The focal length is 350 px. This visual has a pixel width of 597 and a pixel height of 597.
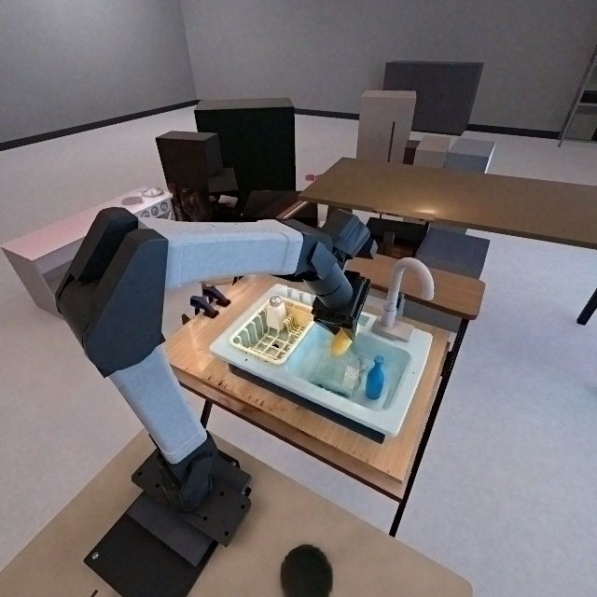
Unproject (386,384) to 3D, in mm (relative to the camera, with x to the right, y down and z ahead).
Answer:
(176, 172, 693)

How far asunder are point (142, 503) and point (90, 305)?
1.374 ft

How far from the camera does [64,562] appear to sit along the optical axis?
20.14 inches

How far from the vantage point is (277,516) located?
1.822ft

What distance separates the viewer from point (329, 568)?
1.643 feet

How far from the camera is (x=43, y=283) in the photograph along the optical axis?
1.87m

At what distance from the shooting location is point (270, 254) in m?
0.41

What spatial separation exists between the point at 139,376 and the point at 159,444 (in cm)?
13.3

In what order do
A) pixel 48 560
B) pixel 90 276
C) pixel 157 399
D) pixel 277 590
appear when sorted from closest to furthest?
pixel 90 276
pixel 157 399
pixel 277 590
pixel 48 560

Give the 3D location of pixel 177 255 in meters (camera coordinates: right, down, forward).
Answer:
(-0.109, -0.039, 0.314)

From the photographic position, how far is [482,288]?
0.82 metres

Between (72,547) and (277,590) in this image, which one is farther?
(72,547)

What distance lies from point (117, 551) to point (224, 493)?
6.60 inches

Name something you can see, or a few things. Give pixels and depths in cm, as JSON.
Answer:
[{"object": "yellow corn", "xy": [341, 346], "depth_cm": 63.5}, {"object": "faucet", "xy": [402, 335], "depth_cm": 70.7}, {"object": "green cloth", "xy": [340, 372], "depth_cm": 70.6}, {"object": "blue bottle", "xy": [378, 382], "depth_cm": 62.9}, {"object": "salt shaker", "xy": [275, 321], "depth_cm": 77.2}, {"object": "toy sink basin", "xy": [298, 371], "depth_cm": 71.4}]

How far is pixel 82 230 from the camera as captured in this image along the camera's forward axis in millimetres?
2023

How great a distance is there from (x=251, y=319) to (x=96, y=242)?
18.32 inches

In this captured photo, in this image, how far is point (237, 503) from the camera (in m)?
0.54

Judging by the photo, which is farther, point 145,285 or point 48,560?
point 48,560
